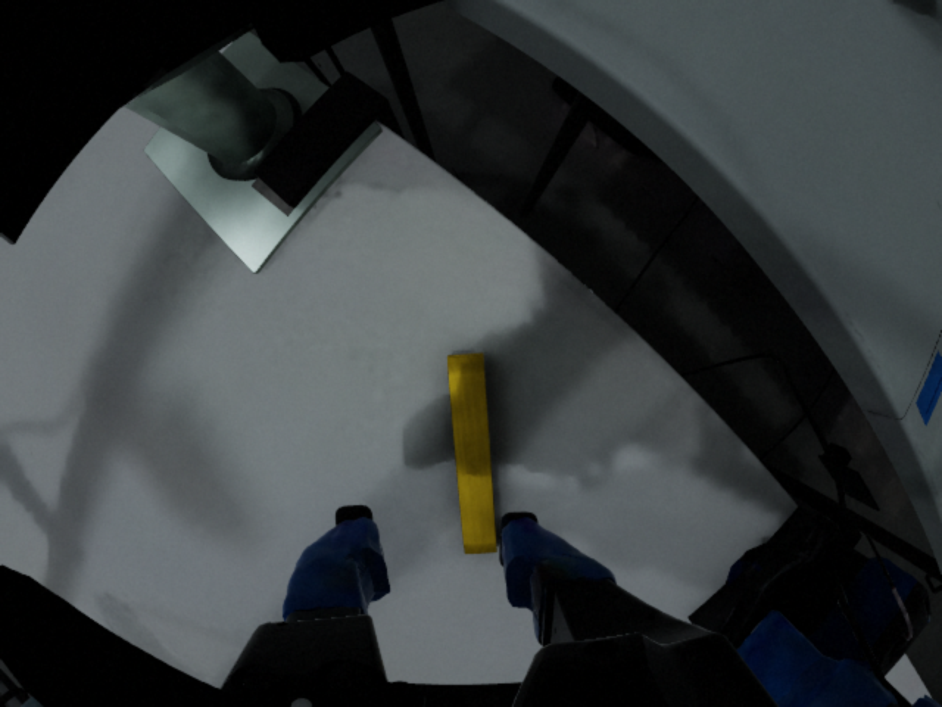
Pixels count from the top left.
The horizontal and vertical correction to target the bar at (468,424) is one centimetre to the right and two centimetres up.
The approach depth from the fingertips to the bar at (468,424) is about four centimetres.
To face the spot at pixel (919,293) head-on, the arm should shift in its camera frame up.
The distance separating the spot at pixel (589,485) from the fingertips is seven centimetres.
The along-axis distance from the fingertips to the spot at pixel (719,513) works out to four centimetres.
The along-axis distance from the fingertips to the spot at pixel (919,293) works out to four centimetres.
